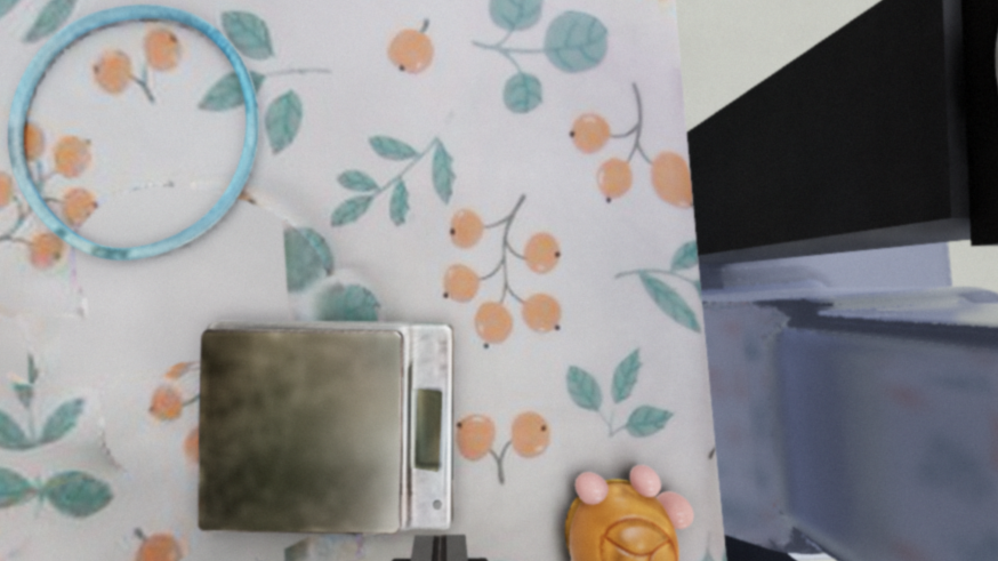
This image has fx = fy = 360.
I need the width of the silver scale located at x=282, y=393.
=> Approximately 12.5 cm.
Who's closer to the camera, the blue ring located at x=38, y=203 or the orange turtle toy located at x=634, y=530?
=> I'd say the orange turtle toy.
How about the blue ring located at x=38, y=203, does it exceed 7 cm across?
=> Yes.
